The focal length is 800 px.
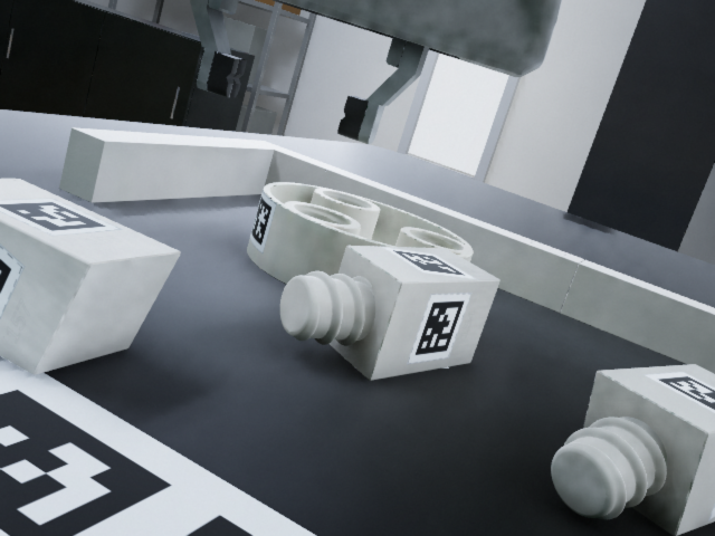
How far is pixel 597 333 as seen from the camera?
1.347 ft

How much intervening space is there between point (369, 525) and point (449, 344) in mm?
117

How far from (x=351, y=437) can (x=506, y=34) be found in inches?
7.24

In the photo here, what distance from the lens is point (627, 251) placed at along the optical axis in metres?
0.751

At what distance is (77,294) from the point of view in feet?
0.616

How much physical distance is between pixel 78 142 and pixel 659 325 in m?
0.295

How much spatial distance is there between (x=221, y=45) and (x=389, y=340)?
0.572 feet

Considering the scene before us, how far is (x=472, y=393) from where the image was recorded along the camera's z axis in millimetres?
275

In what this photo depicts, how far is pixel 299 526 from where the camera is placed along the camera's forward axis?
0.169m

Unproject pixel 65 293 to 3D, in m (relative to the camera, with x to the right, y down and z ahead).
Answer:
(-0.069, 0.006, 0.188)

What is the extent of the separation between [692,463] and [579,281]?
0.220 metres

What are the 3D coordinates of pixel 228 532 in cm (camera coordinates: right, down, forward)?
(-2.6, 5.3, 16.0)

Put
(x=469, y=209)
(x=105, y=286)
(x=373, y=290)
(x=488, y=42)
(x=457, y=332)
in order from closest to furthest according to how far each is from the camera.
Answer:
(x=105, y=286) < (x=373, y=290) < (x=457, y=332) < (x=488, y=42) < (x=469, y=209)

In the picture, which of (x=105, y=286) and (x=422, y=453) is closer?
(x=105, y=286)

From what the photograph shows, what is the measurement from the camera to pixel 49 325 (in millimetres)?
191

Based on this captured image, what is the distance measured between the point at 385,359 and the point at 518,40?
0.145m

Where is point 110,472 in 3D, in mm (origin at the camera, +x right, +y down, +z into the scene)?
(-51, 43, 167)

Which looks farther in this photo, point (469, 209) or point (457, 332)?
point (469, 209)

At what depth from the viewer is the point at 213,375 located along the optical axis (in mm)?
227

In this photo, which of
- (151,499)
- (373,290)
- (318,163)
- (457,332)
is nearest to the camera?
(151,499)

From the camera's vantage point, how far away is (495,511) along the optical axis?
0.200 meters

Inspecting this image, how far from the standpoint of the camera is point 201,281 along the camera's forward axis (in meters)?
0.302

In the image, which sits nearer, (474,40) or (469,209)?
(474,40)
